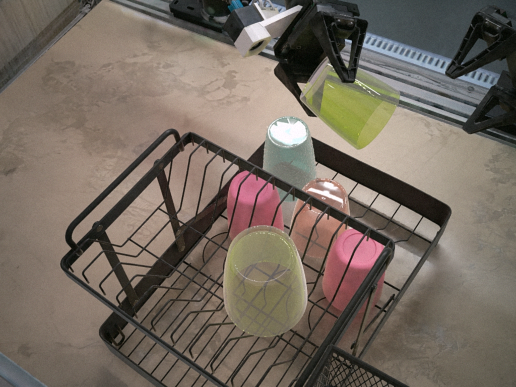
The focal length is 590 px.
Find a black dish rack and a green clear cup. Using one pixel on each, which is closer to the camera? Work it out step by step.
Black dish rack: at (432, 212), depth ≈ 82.4 cm
Green clear cup: at (361, 103), depth ≈ 65.1 cm
Comparison: 65.1 < 82.4
Closer to the camera: green clear cup
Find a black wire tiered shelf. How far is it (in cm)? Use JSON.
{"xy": [330, 349], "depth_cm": 38.9}
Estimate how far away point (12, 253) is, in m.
0.871
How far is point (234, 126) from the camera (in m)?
0.989
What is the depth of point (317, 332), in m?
0.782
